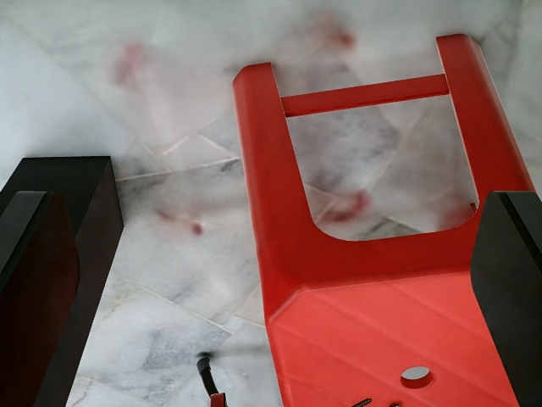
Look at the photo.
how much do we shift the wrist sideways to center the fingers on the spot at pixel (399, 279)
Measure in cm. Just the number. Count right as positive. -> 11.3
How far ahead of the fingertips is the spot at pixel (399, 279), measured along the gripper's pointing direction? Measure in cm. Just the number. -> 31.8
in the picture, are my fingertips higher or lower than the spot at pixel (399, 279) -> higher
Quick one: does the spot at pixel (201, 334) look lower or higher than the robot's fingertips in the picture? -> lower
